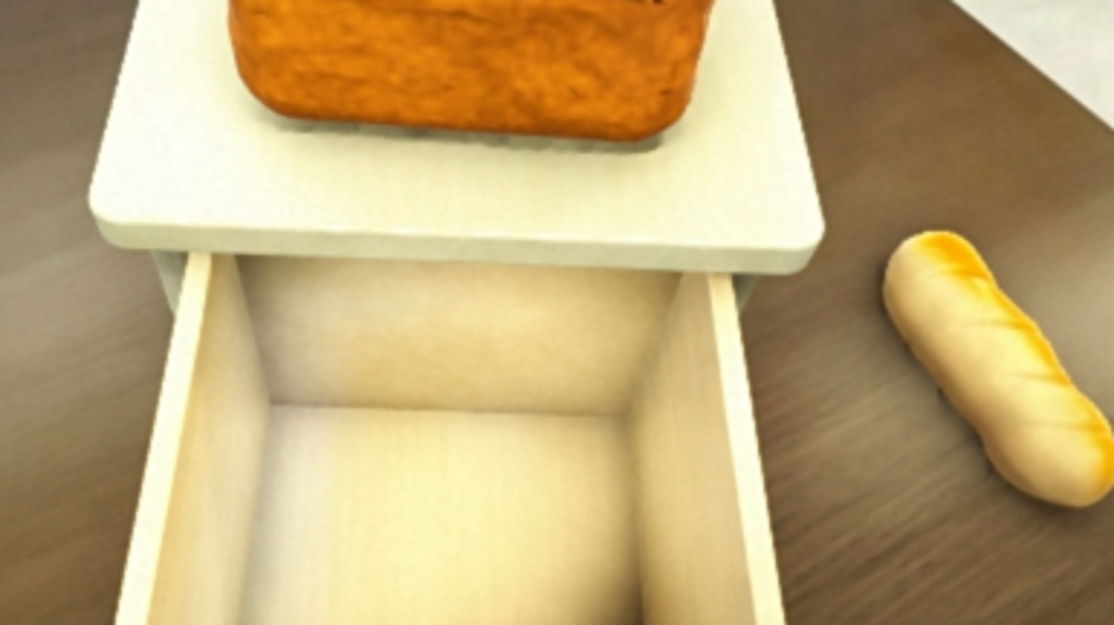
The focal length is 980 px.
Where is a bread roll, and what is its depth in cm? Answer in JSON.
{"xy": [947, 313], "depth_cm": 30.4}
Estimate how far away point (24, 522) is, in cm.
27.3
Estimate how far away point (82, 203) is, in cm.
33.3
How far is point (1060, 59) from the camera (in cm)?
148.4
